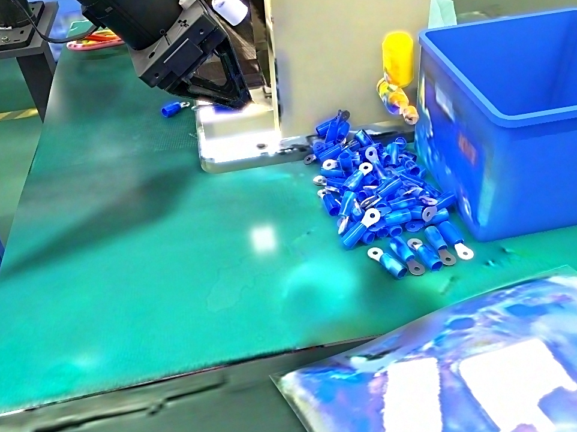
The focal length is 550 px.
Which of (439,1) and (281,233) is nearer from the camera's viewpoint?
(281,233)

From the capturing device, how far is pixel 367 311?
1.521ft

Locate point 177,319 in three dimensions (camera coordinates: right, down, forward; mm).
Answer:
(-93, 87, 470)

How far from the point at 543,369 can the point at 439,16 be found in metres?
0.563

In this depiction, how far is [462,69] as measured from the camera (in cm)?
58.5

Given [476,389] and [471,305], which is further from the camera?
[471,305]

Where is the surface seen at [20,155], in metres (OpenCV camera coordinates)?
(-1.035, -0.234, 2.123)

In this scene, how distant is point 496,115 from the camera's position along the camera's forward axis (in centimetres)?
42.6

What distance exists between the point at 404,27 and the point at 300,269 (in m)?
0.281

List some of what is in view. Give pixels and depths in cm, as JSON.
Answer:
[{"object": "blue bin", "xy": [507, 122], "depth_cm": 42.2}]

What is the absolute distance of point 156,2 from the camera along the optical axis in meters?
0.369

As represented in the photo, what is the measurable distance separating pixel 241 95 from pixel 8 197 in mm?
1750

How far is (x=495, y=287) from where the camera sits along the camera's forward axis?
18.54 inches

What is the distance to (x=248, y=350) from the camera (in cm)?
44.2

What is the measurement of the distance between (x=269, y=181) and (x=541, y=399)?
1.135 feet

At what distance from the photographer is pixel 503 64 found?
0.590 meters

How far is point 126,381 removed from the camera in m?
0.428

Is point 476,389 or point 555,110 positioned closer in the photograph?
point 476,389
